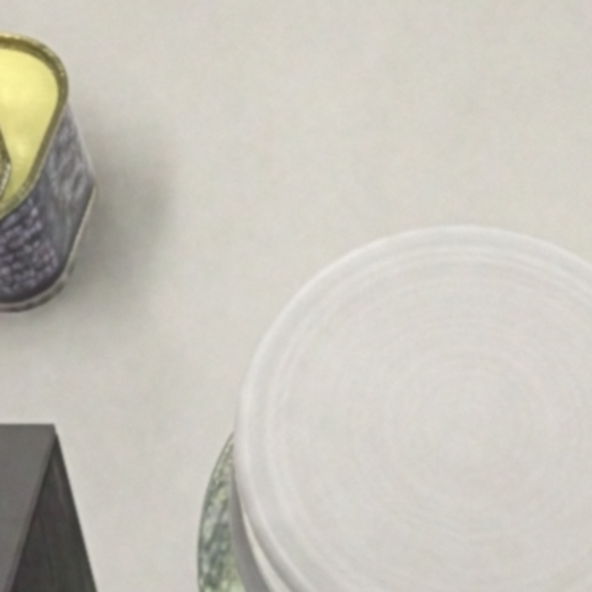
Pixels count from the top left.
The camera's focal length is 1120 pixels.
What distance is the spot at (42, 102) from the camera at?
1. 11.0 in
2. 32.2 in
3. 18.8 in
=> 1
Find the distance between the spot at (315, 359) and the camera.
1. 3.7 in
2. 6.2 in
=> 1
Between the spot at (415, 376) and the spot at (135, 348), which is nearer the lens?
1. the spot at (415, 376)
2. the spot at (135, 348)
=> 1
What is the depth value of the spot at (292, 226)?
1. 12.3 in
2. 3.7 in
3. 6.7 in
=> 1
Is the spot at (559, 81) less than 30 in away from where the picture was taken?
1. Yes
2. No
=> 1
Depth estimate for the spot at (92, 100), please.
1. 27.5 in
2. 3.1 in
3. 6.4 in
4. 13.2 in
=> 4
Find the real distance, not the image one, between the spot at (315, 359) and the spot at (559, 81).
1. 6.4 in
2. 16.3 in
3. 10.2 in
=> 3
